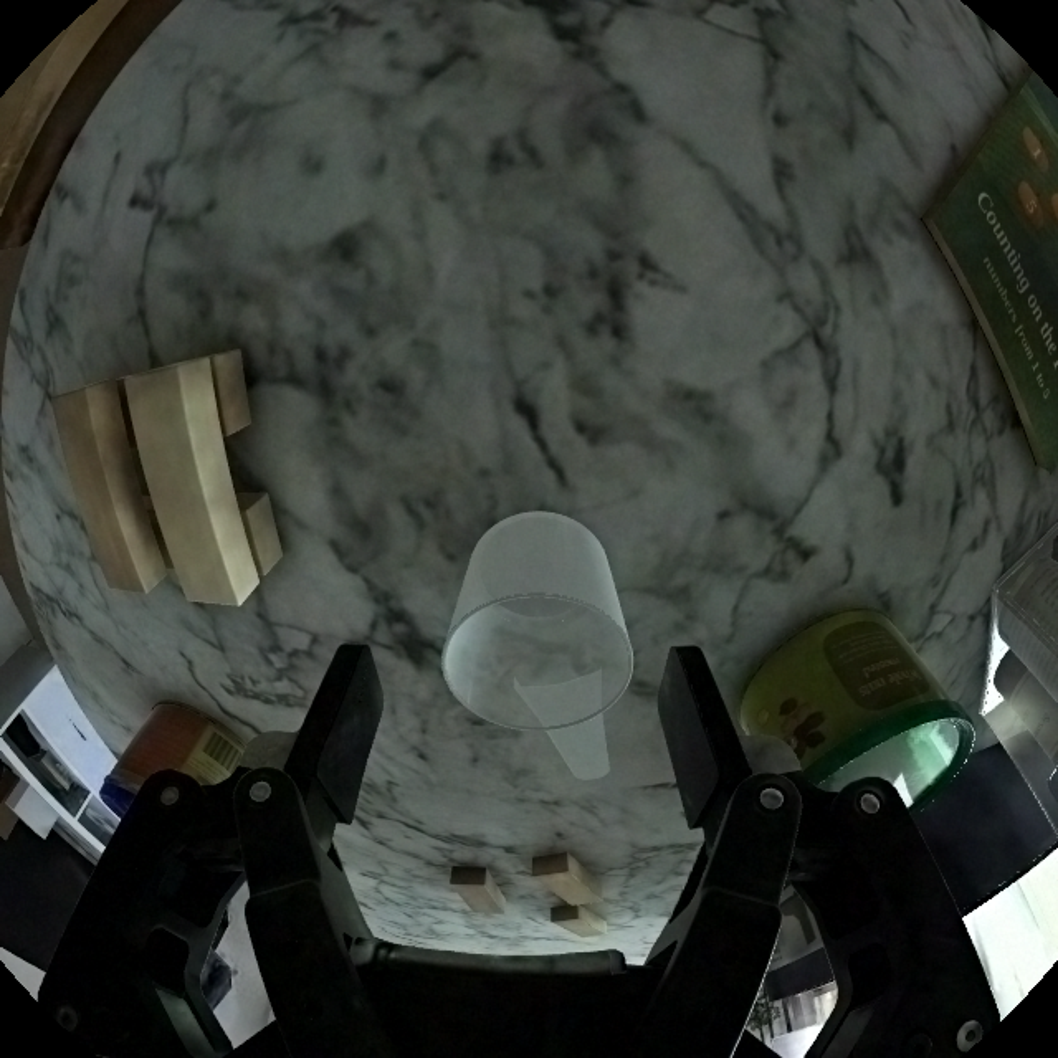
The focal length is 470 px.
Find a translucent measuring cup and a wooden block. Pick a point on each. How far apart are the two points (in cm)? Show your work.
Translucent measuring cup: pixel (546, 647), depth ≈ 15.2 cm
Wooden block: pixel (227, 397), depth ≈ 11.6 cm
Gap across the image ≈ 12.3 cm
Depth gap = 15.2 - 11.6 = 3.6 cm
Straight-line distance = √(gap across the image² + depth gap²) = √(12.3² + 3.6²) = 12.8 cm
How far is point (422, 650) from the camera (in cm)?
17.1
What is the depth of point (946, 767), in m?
0.113
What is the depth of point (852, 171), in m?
0.089
